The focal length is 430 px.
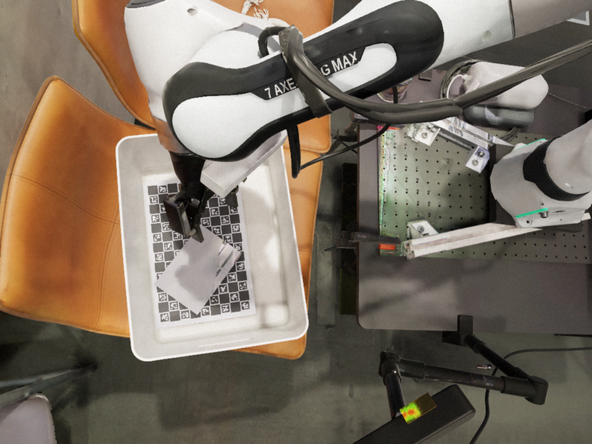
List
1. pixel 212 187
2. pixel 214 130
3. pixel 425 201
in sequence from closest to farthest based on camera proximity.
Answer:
pixel 214 130 → pixel 212 187 → pixel 425 201

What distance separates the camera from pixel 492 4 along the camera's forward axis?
320 mm

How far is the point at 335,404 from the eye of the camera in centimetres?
158.1

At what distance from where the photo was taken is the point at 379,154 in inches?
36.85

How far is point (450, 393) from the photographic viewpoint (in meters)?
0.440

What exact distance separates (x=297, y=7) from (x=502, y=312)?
33.47 inches

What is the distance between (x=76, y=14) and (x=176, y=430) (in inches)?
52.18

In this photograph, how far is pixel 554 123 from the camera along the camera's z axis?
1040 millimetres

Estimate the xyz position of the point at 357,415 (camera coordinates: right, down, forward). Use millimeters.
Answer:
(229, 722, 1588)

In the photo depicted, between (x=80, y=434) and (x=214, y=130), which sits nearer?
(x=214, y=130)

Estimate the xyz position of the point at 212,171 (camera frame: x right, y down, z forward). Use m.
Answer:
(-0.099, -0.059, 0.503)

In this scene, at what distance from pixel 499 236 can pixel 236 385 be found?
1059mm

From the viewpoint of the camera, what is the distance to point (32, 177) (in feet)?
2.048

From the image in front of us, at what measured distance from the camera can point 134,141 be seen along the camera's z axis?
2.493ft

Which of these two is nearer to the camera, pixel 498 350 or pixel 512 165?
pixel 512 165

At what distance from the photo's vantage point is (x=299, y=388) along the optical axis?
1569mm

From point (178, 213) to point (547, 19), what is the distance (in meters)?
0.457
